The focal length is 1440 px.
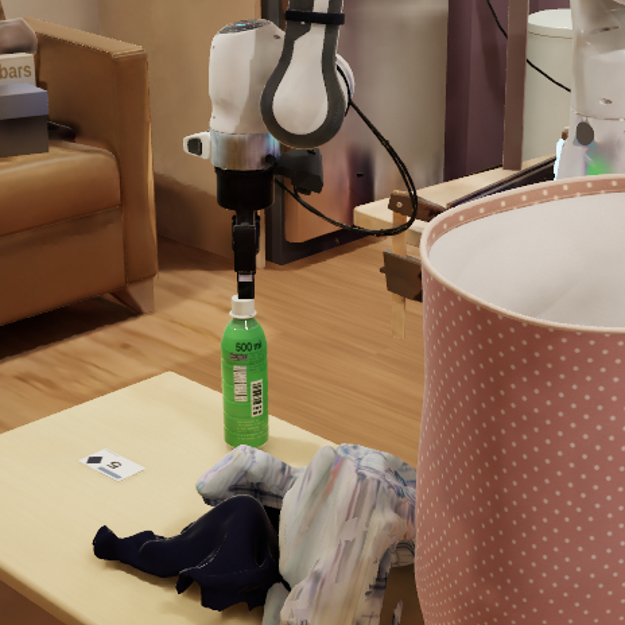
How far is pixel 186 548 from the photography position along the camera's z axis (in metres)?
1.62

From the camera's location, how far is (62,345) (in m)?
3.45

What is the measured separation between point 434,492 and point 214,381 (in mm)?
1916

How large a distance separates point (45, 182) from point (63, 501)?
1.60m

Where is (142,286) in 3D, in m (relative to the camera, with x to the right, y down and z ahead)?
(-0.428, -0.066, 3.610)

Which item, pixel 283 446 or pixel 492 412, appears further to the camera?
pixel 283 446

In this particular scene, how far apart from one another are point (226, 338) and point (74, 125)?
177.7 cm

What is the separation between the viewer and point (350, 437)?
298.6cm

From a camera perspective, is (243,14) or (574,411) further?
(243,14)

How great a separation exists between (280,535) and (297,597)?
8.6 cm

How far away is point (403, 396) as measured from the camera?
317.0 centimetres

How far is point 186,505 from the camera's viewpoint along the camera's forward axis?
1.81 m

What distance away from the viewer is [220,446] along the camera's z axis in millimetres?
1967

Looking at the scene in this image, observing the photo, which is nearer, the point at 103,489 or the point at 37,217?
the point at 103,489

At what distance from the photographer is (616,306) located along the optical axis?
1.52m

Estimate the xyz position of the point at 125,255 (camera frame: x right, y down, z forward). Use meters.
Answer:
(-0.458, -0.141, 3.531)

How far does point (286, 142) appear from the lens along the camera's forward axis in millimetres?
1698
